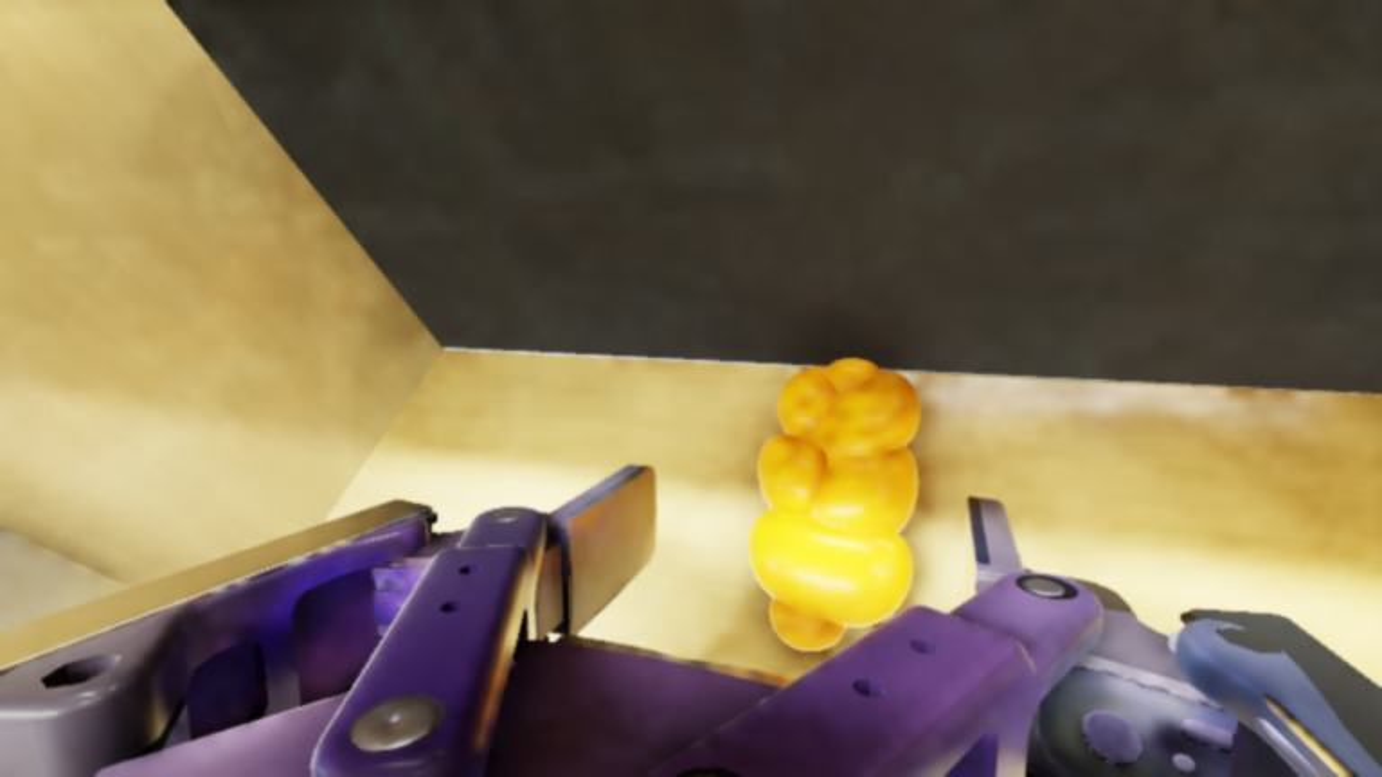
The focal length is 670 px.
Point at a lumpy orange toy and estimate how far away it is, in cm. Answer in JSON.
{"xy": [844, 547], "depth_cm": 14.9}
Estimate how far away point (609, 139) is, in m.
0.167
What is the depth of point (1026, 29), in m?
0.121
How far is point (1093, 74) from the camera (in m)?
0.123
